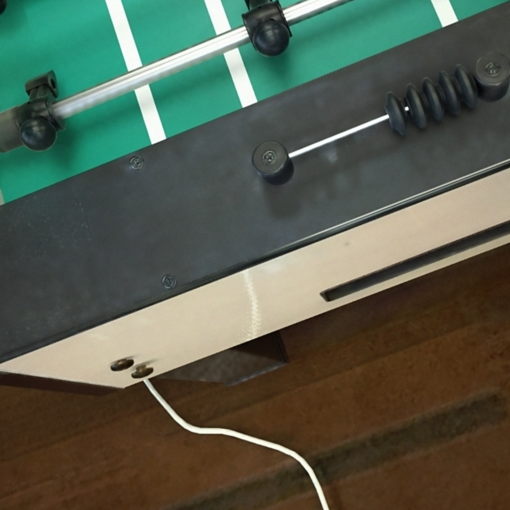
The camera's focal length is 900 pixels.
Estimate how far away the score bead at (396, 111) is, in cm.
62.6
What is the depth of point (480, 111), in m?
0.649
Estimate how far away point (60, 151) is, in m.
0.834
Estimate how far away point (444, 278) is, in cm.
148.4
